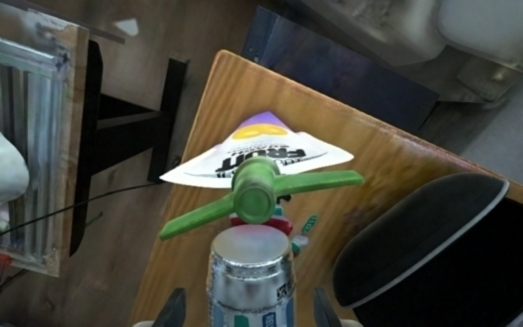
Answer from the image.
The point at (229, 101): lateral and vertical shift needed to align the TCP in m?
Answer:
left 0.019 m and up 0.142 m
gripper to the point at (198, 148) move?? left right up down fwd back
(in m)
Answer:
left 0.047 m, up 0.104 m and forward 0.036 m
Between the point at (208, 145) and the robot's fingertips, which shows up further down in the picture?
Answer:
the robot's fingertips
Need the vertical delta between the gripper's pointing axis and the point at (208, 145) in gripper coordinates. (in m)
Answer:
up 0.106 m
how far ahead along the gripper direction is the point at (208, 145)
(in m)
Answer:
0.036 m
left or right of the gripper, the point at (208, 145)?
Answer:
left
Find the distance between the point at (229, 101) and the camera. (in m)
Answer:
0.182 m
